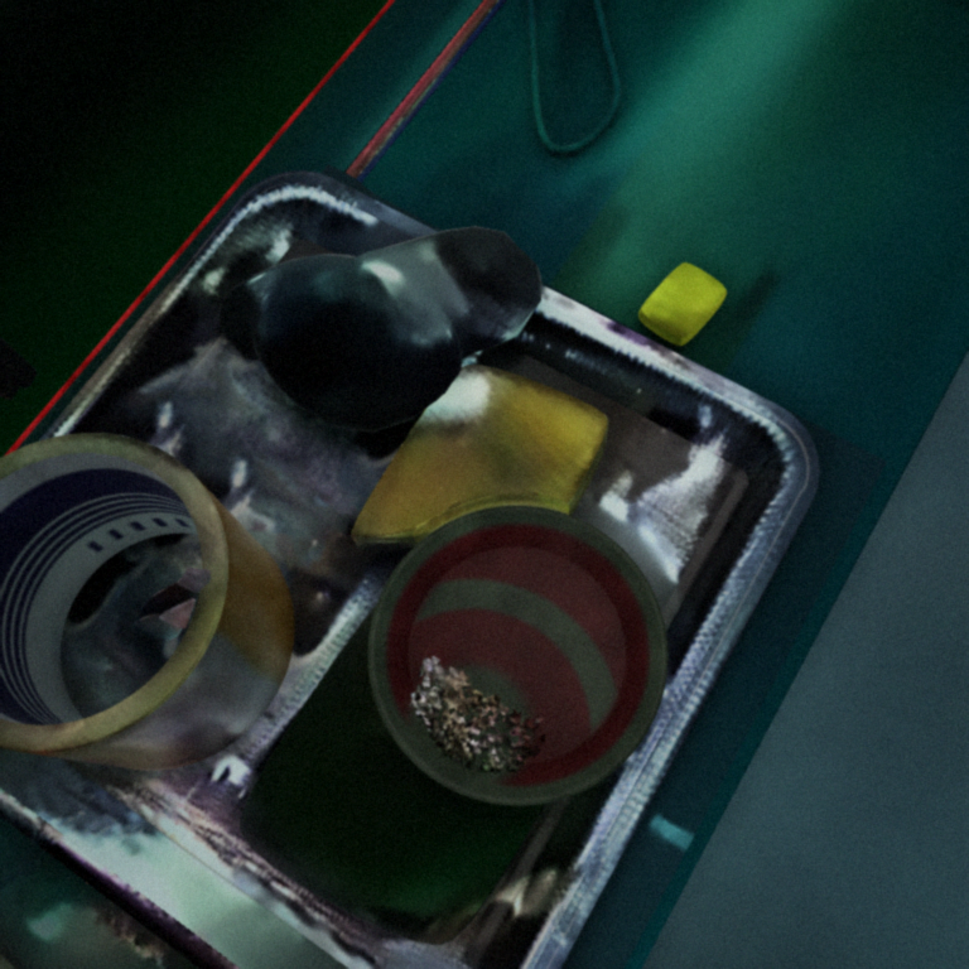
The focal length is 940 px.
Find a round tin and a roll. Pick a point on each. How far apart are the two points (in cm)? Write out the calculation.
Round tin: at (565, 663), depth ≈ 30.9 cm
Roll: at (43, 509), depth ≈ 28.7 cm
Offset in the image plane ≈ 16.9 cm
Depth offset = 30.9 - 28.7 = 2.2 cm
Straight-line distance = sqrt(offset in the image plane^2 + depth offset^2) = sqrt(16.9^2 + 2.2^2) = 17.0 cm
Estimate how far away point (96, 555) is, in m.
0.327
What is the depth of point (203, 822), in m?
0.303
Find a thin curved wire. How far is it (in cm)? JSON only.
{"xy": [536, 91], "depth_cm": 40.2}
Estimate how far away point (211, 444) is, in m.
0.348
